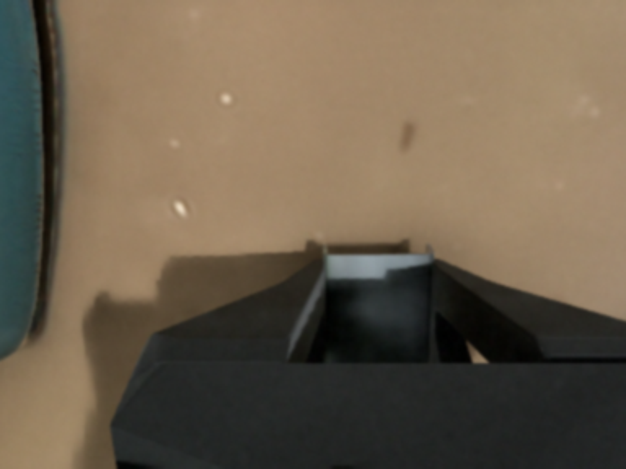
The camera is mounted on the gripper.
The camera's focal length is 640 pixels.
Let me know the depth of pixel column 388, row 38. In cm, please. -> Estimated at 16.1cm.
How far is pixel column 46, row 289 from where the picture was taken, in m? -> I'd estimate 0.184m.
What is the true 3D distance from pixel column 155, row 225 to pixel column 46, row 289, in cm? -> About 3.7cm.
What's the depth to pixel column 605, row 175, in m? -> Pixel column 605, row 175 sits about 0.166m away.
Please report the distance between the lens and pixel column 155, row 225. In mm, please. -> Depth: 177mm.
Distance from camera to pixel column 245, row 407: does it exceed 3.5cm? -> Yes.
